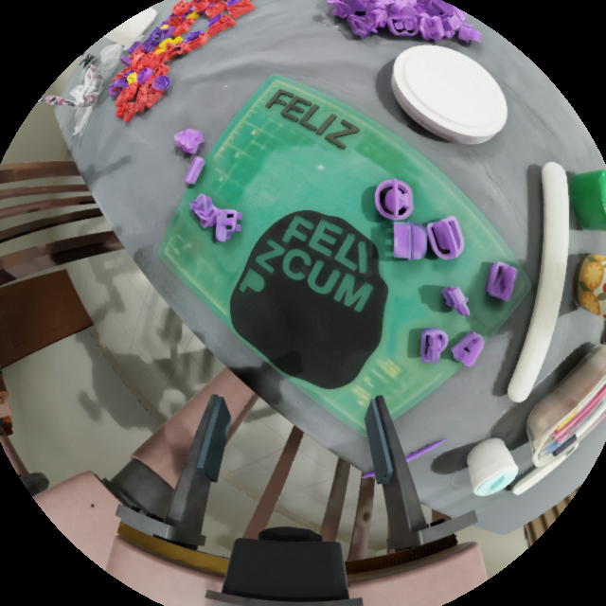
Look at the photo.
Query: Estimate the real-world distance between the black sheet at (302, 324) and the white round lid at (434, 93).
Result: 8.6 inches
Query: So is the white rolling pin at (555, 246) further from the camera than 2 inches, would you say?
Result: Yes
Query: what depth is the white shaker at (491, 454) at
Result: 5.9 inches
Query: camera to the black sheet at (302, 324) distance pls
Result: 7.5 inches
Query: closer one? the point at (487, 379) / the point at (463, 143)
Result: The point at (463, 143)
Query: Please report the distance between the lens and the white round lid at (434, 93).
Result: 3.9 inches
